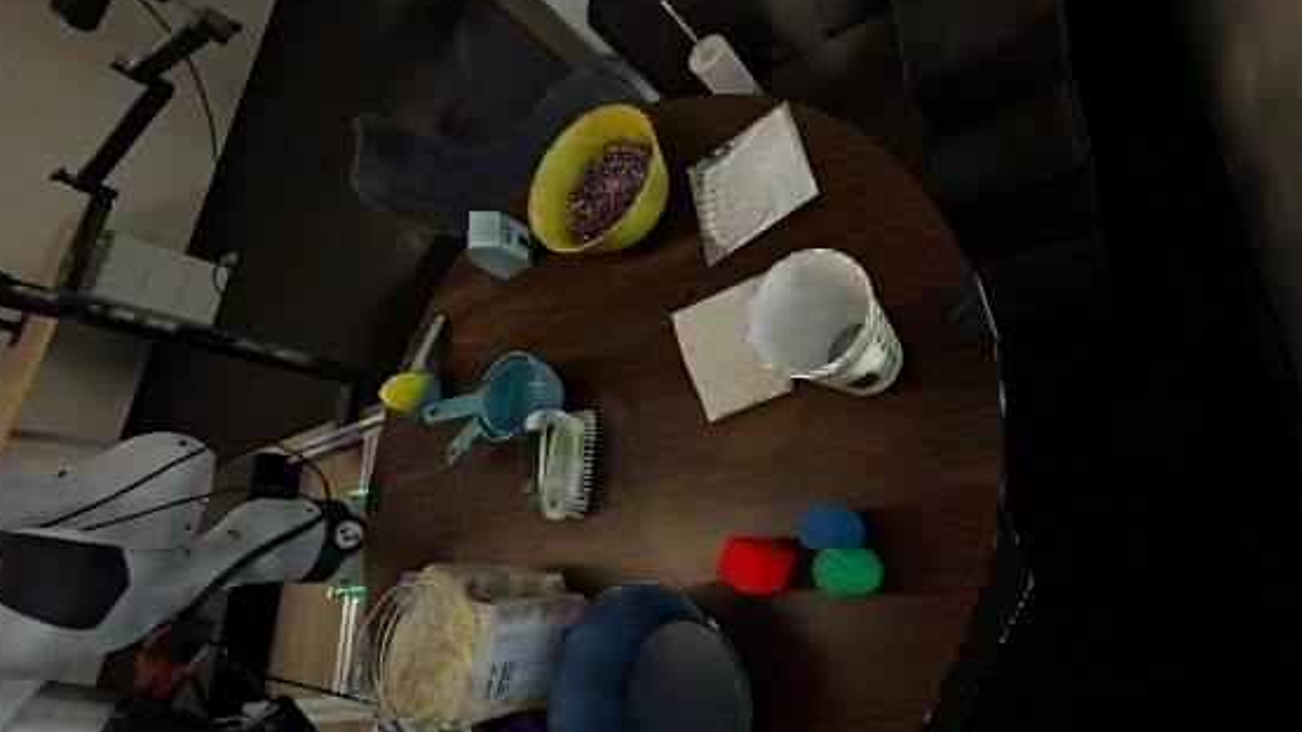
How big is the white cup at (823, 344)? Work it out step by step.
Real size ~ 11.0 cm
Opposite edges: (783, 259), (846, 391)
Size in the image = sqrt((846 - 783)**2 + (391 - 259)**2) = 146 px
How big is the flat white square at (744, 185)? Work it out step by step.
Real size ~ 12.5 cm
Opposite edges: (699, 216), (802, 147)
Size in the image = sqrt((802 - 699)**2 + (216 - 147)**2) = 124 px
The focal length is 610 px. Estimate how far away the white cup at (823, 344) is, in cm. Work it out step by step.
Distance from the camera = focal length * real size / size in the image = 610 * 11.0 / 146 = 46.0 cm
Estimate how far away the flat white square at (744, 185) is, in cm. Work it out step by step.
Distance from the camera = focal length * real size / size in the image = 610 * 12.5 / 124 = 61.5 cm
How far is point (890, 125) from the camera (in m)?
1.42
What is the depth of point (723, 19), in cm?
152.6
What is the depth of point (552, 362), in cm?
68.5
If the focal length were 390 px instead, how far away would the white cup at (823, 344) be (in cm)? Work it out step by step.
Distance from the camera = focal length * real size / size in the image = 390 * 11.0 / 146 = 29.4 cm
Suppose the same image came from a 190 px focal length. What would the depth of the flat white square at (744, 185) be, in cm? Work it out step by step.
Distance from the camera = focal length * real size / size in the image = 190 * 12.5 / 124 = 19.2 cm
